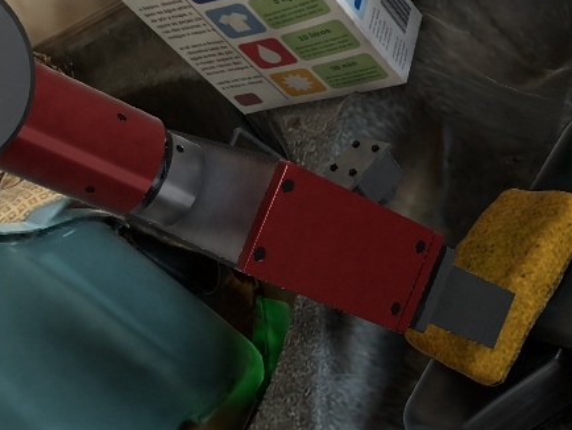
**Report the depth difference of the spot at pixel (162, 239) with respect to the spot at pixel (413, 323). Say it as you would aloud.**
four hundred fifty-six millimetres

**Is the gap between the camera and the spot at pixel (261, 63) smaller than 400 millimetres?**
nope

**Could you check if the spot at pixel (352, 173) is closer to the camera than 1000 millimetres?**
yep

**the depth at the spot at pixel (107, 337)? Say it as you would aloud.**
six hundred ninety-four millimetres

**Using depth, how far is the spot at pixel (107, 337) from the spot at pixel (352, 173)? Say it as you would aloud.**
two hundred ninety-one millimetres

**Quick one: depth of the spot at pixel (322, 313)? Say it as you would aloud.**
six hundred six millimetres

**Camera-to-spot at pixel (422, 195) range? Say it as you would aloud.**
six hundred seventy millimetres

